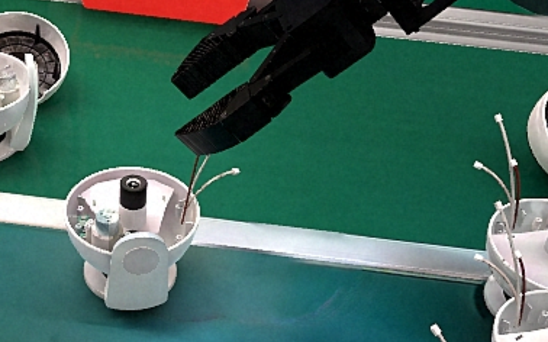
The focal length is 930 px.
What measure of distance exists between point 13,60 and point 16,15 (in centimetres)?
10.1

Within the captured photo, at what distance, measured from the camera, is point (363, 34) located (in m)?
0.676

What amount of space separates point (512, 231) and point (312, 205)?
7.95 inches

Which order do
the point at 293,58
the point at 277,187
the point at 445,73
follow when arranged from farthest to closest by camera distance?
the point at 445,73 → the point at 277,187 → the point at 293,58

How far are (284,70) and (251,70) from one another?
49.6 centimetres

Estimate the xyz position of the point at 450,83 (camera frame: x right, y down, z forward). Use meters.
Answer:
(0.219, -0.109, 1.191)

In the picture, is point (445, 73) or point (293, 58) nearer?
point (293, 58)

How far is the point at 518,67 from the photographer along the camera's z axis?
124.1 cm

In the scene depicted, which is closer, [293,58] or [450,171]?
[293,58]

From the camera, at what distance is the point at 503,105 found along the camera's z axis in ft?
3.825

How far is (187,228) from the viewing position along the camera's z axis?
32.41 inches

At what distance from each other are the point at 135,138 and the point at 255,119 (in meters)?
0.375

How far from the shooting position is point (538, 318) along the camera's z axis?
2.648ft

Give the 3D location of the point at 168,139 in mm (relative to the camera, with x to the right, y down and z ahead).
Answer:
(-118, -35, 1033)

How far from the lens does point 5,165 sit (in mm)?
965

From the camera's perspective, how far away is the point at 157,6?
1229 millimetres

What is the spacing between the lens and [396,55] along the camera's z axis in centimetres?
123.0

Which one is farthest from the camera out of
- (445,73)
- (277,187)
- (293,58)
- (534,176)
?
(445,73)

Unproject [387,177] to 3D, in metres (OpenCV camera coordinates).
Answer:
(0.123, 0.007, 1.027)

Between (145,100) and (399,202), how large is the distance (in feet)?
1.044

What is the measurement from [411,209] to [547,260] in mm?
184

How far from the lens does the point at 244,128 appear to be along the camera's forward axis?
0.683 metres
